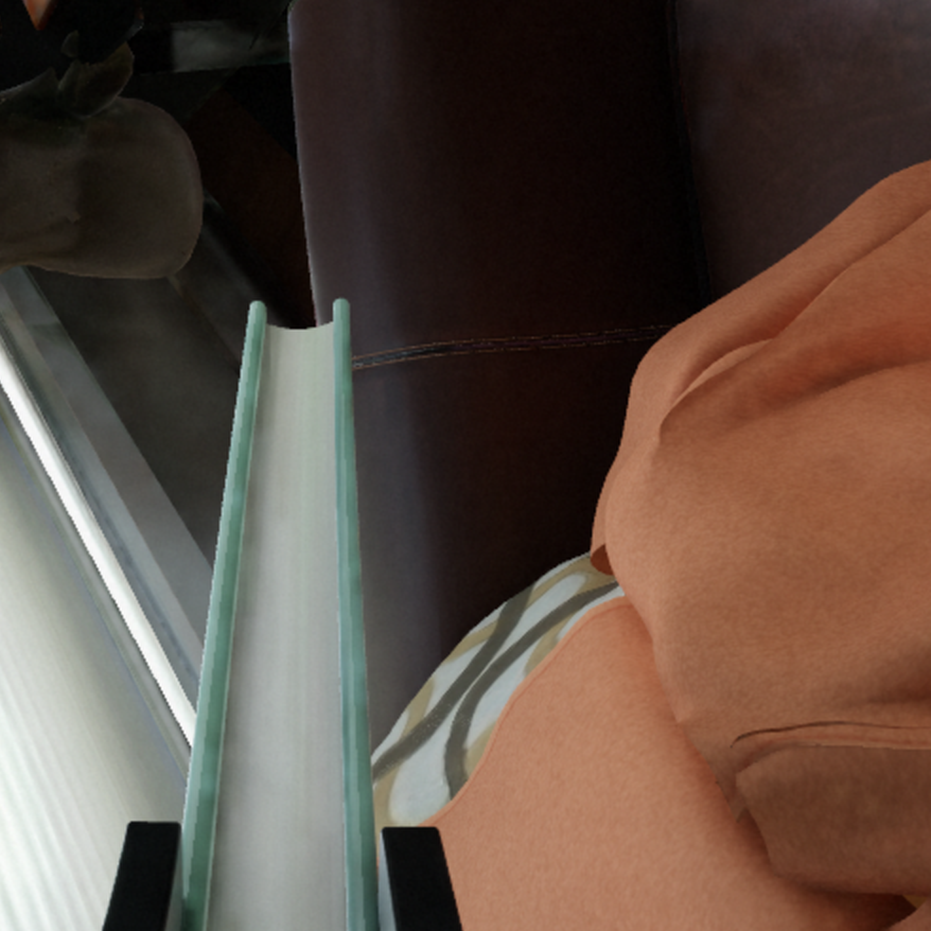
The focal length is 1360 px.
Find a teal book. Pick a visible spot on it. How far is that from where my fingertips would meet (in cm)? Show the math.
Where the fingertips would meet: at (279, 901), depth ≈ 17.1 cm
Teal book: at (269, 771), depth ≈ 20.2 cm
Ahead = object depth - fingertip depth = 20.2 - 17.1 = 3.1 cm
Right of the fingertips ≈ -0.2 cm
Down from the fingertips ≈ -0.8 cm
Total distance = sqrt(ahead^2 + right^2 + down^2) = sqrt(3.1^2 + (-0.2)^2 + (-0.8)^2) = 3.2 cm
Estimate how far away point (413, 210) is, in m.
0.753
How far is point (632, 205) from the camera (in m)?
0.836
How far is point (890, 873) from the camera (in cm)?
35.8
